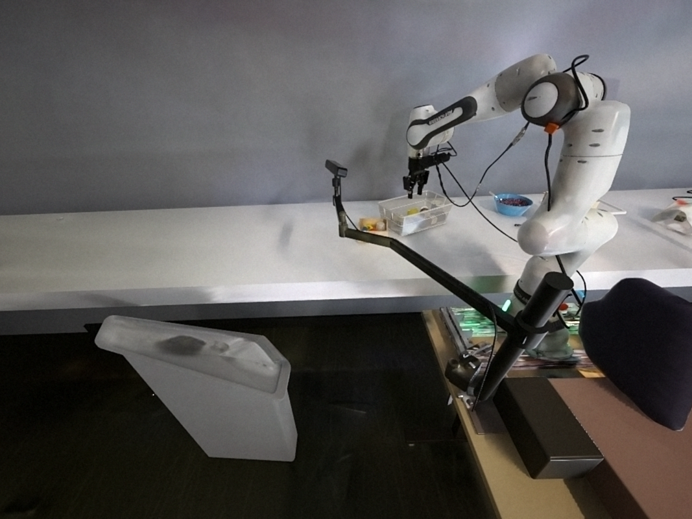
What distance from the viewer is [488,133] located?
1415 millimetres

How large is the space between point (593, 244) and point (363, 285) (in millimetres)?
655

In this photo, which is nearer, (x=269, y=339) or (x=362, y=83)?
(x=362, y=83)

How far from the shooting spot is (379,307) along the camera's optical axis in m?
2.110

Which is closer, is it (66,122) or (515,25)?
(515,25)

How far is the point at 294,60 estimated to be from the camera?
1.219m

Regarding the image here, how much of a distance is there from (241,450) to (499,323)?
1.483 meters

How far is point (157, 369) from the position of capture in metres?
0.969

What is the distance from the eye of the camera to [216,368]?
39.56 inches

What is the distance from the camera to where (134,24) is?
1.134 m

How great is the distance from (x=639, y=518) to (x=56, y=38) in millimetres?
2383

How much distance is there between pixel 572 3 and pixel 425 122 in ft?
3.206

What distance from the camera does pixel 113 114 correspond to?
1.320 m

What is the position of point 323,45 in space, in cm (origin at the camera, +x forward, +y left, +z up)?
(119.3, 10.0, 96.0)

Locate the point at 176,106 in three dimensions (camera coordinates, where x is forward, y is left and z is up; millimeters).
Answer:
(1309, 843, 758)

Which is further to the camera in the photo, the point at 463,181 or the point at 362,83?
the point at 463,181

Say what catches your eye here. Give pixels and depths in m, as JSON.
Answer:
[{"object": "grey tub", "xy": [193, 379], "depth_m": 0.994}, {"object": "clear plastic bin", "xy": [412, 223], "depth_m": 1.213}, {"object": "white plastic bag", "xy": [681, 220], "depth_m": 1.192}]

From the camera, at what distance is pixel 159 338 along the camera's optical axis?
3.217ft
